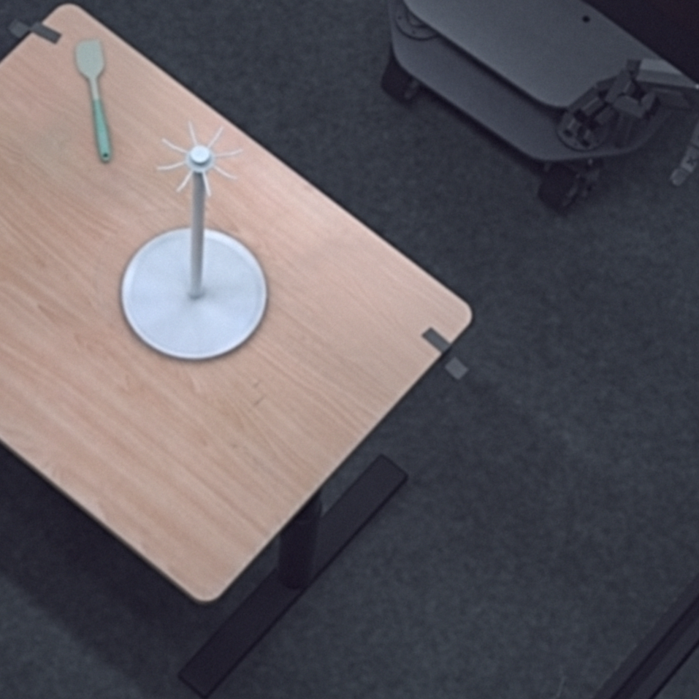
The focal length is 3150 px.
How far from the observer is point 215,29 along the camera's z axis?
543.4cm

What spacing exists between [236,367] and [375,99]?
1.03 metres

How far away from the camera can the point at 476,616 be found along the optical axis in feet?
16.42

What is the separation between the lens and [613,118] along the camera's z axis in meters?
5.13

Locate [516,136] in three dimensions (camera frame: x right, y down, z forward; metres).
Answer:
(0.271, -0.346, 5.111)

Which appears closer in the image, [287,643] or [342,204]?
[287,643]

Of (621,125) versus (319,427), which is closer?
(319,427)

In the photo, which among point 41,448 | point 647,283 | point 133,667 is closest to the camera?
point 41,448

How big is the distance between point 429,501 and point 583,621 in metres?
0.31

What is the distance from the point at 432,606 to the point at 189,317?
0.76 m

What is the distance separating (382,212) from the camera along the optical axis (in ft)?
17.39

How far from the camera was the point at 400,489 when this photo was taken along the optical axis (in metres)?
5.09

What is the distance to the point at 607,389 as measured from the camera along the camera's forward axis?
518.8 centimetres

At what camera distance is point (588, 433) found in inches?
202.85

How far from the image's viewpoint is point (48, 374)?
4.47 m

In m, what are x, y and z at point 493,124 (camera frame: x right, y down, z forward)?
(0.234, -0.365, 5.118)

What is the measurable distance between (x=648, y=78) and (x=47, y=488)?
125.5 centimetres
